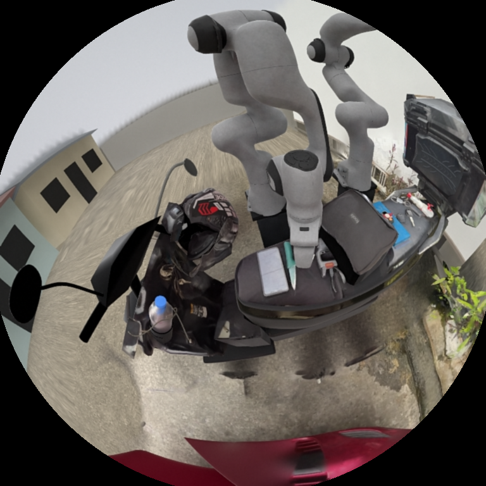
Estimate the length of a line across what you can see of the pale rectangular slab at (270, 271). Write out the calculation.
Real size ≈ 7.7 cm
Opposite edges: (260, 274), (284, 268)
Size in pixels = √((284 − 260)² + (274 − 268)²) = 25 px
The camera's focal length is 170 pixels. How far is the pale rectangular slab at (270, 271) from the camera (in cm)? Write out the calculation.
Depth = focal length × real size ÷ size in pixels = 170 × 7.7 ÷ 25 = 52.4 cm
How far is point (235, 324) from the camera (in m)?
0.659
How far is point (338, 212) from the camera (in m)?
0.445
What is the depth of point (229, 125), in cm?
42.1
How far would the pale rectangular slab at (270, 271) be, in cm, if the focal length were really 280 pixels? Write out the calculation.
Depth = focal length × real size ÷ size in pixels = 280 × 7.7 ÷ 25 = 86.2 cm
